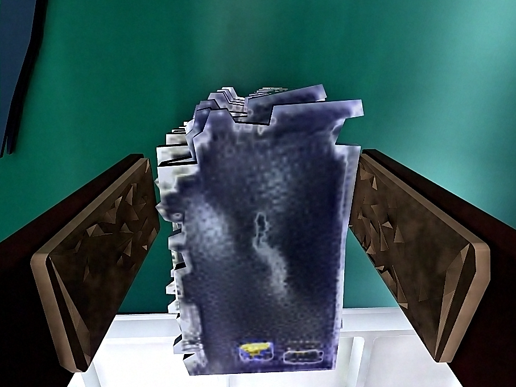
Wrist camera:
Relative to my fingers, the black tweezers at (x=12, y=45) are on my left.
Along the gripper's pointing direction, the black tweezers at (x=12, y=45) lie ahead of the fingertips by 34 mm.
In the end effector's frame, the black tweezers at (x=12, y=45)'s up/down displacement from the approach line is 40 mm up.
